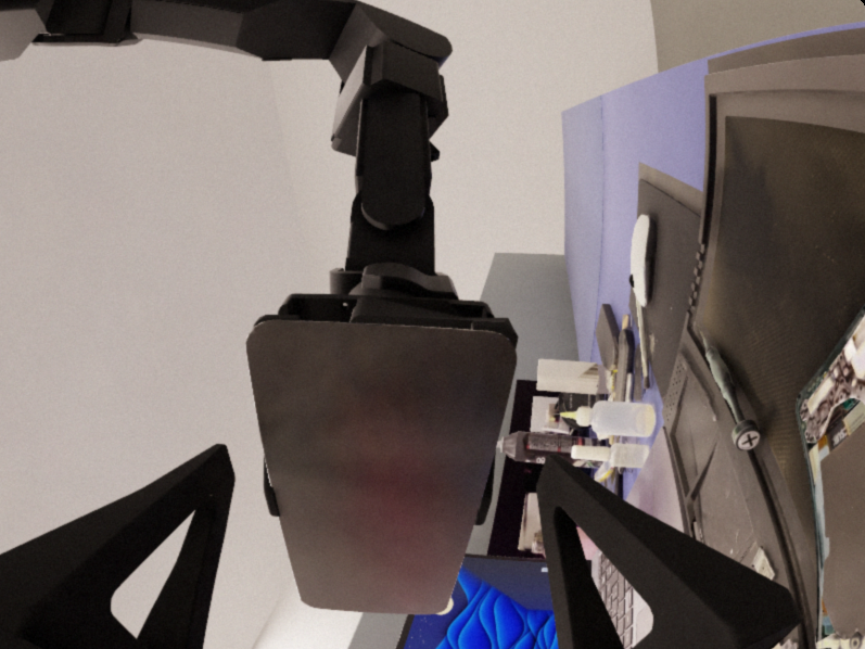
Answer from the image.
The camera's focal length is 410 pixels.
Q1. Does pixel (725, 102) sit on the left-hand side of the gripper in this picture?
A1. no

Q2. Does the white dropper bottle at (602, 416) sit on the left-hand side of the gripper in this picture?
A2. no

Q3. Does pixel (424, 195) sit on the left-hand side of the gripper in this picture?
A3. no

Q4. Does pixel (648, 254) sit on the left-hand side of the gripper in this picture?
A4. no

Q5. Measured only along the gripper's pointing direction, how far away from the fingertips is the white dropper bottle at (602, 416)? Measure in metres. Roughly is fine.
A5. about 0.23 metres

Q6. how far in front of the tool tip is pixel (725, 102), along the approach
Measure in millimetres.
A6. about 148 millimetres

